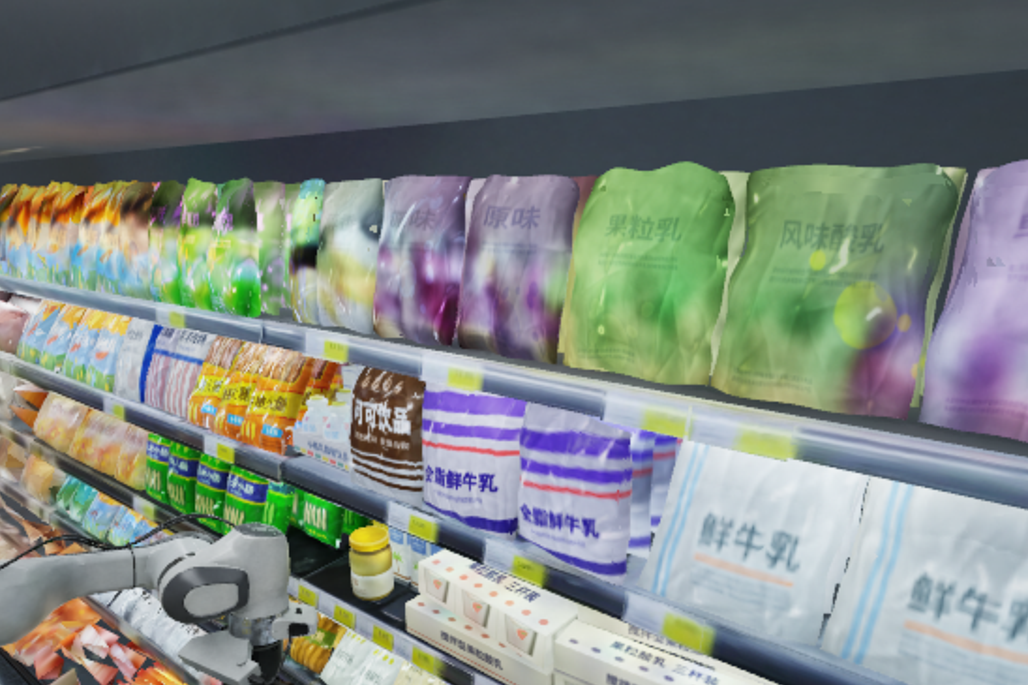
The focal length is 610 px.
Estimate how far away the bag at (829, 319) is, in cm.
53.0
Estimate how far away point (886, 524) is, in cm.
53.4
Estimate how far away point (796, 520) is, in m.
0.568
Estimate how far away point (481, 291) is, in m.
0.743
